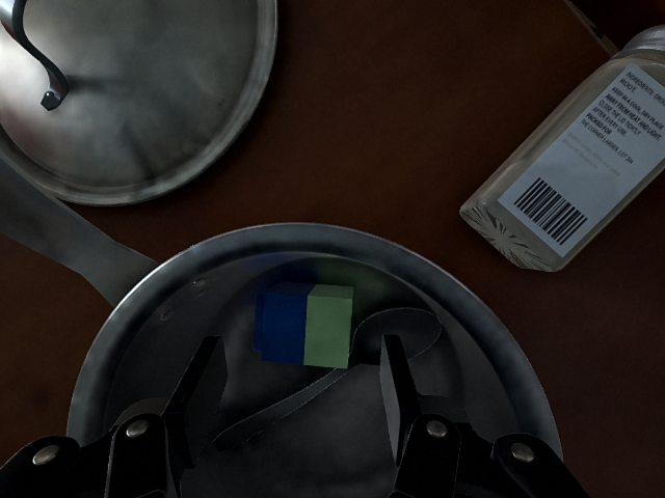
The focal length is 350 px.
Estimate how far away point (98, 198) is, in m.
0.194
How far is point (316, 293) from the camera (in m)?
0.159
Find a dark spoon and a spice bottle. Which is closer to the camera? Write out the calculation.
Dark spoon: pixel (416, 341), depth ≈ 17.3 cm
Spice bottle: pixel (584, 188), depth ≈ 13.3 cm
Depths: 13.3 < 17.3
Closer: spice bottle
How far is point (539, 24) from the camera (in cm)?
17.6
